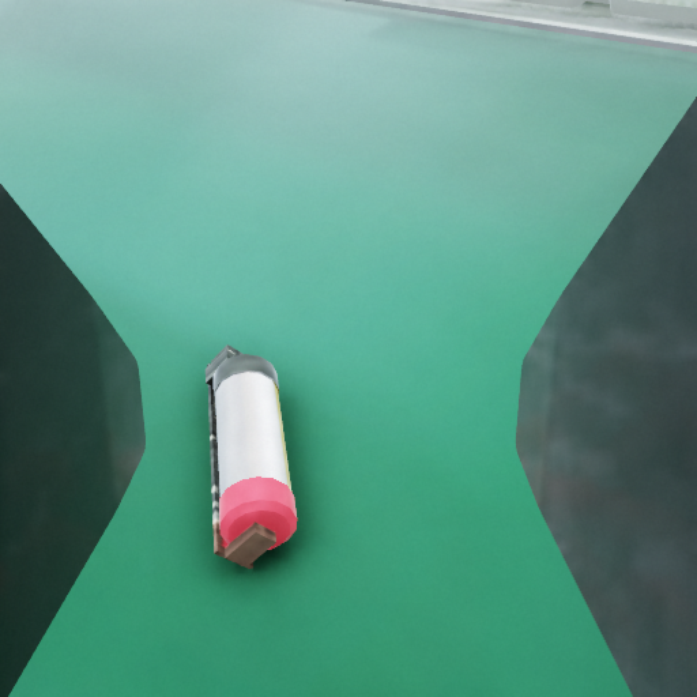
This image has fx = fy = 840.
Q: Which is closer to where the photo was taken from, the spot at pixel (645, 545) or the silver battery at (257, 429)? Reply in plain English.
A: The spot at pixel (645, 545) is the nearer one.
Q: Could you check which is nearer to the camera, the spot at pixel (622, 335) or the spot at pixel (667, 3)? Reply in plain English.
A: The spot at pixel (622, 335) is nearer the lens.
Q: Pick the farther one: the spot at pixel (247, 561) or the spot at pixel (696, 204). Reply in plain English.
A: I'd go with the spot at pixel (247, 561).
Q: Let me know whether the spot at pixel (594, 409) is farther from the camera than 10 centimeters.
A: no
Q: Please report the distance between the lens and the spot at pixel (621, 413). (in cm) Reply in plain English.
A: About 6.6 centimeters from the camera.
